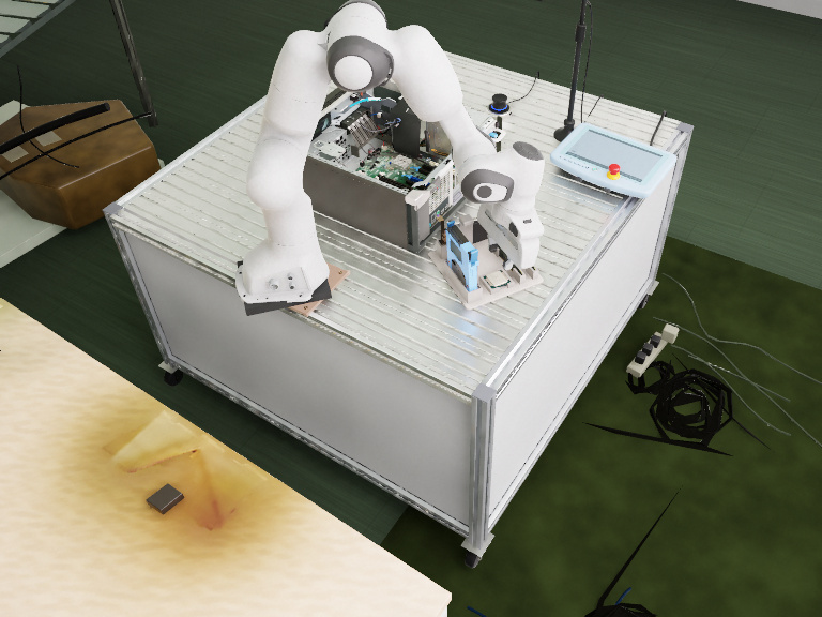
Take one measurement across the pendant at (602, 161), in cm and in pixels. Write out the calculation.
True size ≈ 30.2 cm
Opposite edges: (561, 168), (669, 152)
Size in the image = sqrt((669 - 561)^2 + (168 - 152)^2) = 109 px
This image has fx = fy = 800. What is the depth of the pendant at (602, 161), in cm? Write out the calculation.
Distance = focal length * true size / size in the image = 800 * 30.2 / 109 = 221.7 cm
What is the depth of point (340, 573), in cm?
147.8
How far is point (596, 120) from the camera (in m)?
2.392
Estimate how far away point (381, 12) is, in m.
1.518
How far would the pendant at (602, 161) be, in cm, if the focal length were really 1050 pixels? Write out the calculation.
Distance = focal length * true size / size in the image = 1050 * 30.2 / 109 = 290.9 cm
